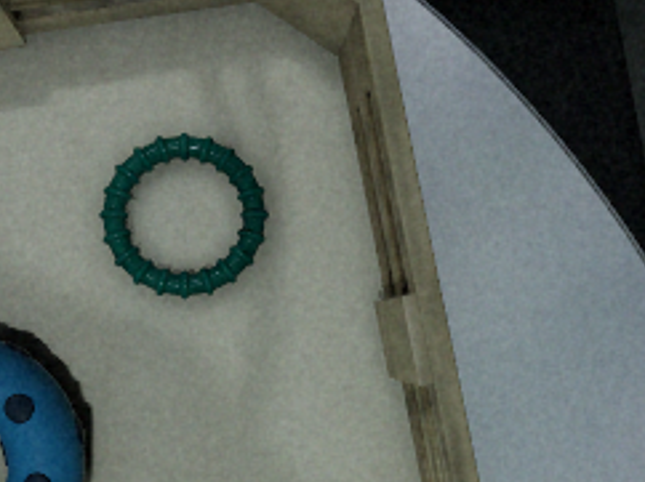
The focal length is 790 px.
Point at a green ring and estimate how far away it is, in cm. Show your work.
Position in the image: (158, 153)
Opposite edges: (104, 231), (263, 200)
Span in the image = √((263 - 104)² + (231 - 200)²) = 162 px
True span ≈ 6.1 cm
Depth = focal length · true span / span in the image = 790 · 6.1 / 162 = 29.7 cm
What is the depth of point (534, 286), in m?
0.321
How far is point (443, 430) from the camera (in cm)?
25.8
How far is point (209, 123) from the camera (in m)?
0.313
